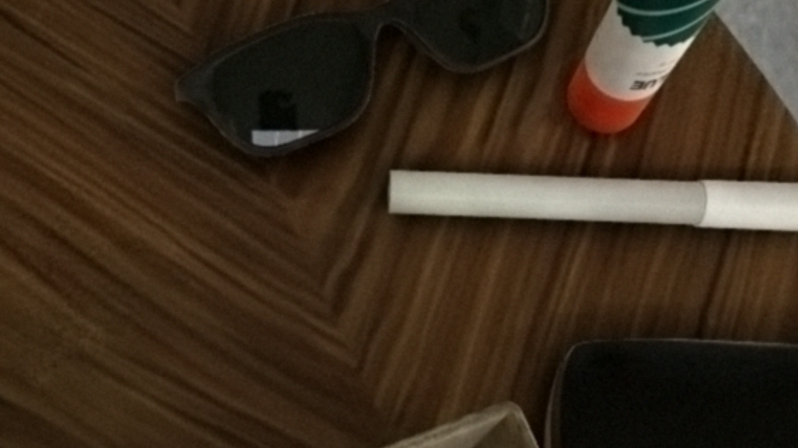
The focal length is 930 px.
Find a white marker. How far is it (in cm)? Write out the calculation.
Pixel: (533, 194)
Opposite edges: (387, 191), (704, 203)
Span in pixels = √((704 − 387)² + (203 − 191)²) = 317 px
Physical span ≈ 10.3 cm
Depth = focal length × physical span / span in pixels = 930 × 10.3 / 317 = 30.2 cm
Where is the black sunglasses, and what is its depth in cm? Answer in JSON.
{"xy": [493, 14], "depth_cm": 31.7}
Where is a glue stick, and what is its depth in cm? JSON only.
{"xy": [629, 56], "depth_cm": 27.6}
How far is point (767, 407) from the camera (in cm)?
27.0
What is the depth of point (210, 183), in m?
0.315
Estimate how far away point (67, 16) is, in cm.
33.0
